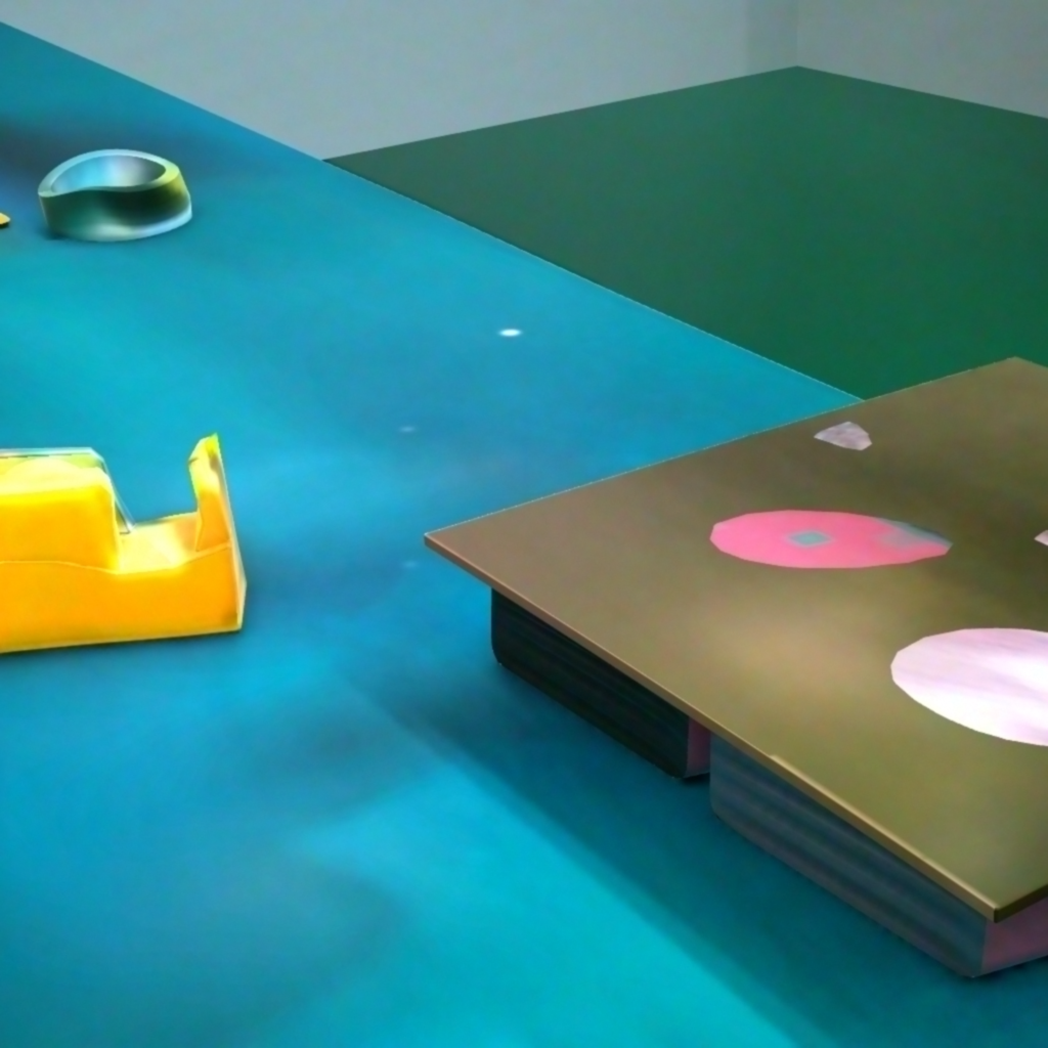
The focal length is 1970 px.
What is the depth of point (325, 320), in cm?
133.6
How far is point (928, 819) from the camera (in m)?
0.62
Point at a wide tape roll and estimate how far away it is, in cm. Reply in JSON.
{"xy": [101, 198], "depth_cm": 152.6}
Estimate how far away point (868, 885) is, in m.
0.69
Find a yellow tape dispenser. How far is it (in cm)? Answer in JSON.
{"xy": [164, 572], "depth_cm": 89.8}
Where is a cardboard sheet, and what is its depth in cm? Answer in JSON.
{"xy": [583, 564], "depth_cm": 79.8}
